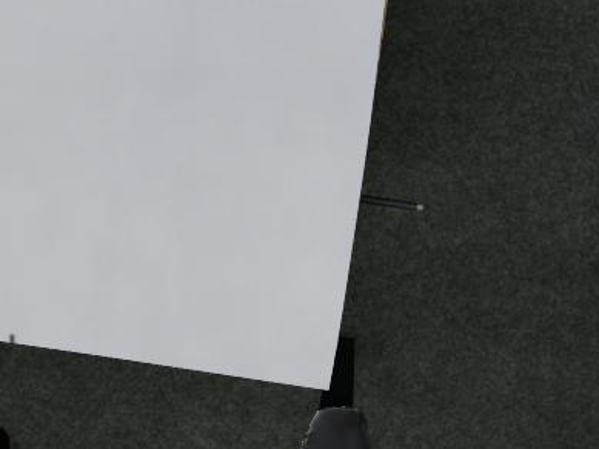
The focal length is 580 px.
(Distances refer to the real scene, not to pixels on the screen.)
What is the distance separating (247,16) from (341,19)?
60mm

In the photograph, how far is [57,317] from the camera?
404 mm

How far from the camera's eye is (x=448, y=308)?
103.8 cm

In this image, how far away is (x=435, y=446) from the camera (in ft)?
3.51

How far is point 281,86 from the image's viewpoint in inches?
14.62

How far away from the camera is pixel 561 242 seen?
1.00 meters

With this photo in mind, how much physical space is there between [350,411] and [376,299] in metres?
0.97

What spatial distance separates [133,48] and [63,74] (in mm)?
48

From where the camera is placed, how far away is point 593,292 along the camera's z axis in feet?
3.30

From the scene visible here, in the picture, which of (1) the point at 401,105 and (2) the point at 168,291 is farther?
(1) the point at 401,105

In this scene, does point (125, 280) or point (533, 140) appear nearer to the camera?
point (125, 280)

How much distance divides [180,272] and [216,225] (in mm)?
40

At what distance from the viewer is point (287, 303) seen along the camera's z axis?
384 millimetres

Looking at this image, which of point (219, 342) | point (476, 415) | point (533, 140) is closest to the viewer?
point (219, 342)

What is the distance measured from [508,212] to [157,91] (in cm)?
78.5

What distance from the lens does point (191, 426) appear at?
111.6cm

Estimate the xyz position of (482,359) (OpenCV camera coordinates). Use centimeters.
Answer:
(33.9, 25.0, 104.2)

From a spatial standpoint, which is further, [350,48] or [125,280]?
[125,280]

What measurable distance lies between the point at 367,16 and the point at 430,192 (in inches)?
27.17

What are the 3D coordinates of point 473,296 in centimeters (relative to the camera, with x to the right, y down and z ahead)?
(31.9, 13.1, 103.1)

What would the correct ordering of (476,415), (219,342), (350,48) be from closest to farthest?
1. (350,48)
2. (219,342)
3. (476,415)

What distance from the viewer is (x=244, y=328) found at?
389 mm

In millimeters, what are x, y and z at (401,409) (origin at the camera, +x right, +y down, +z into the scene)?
(191, 347, 1069)
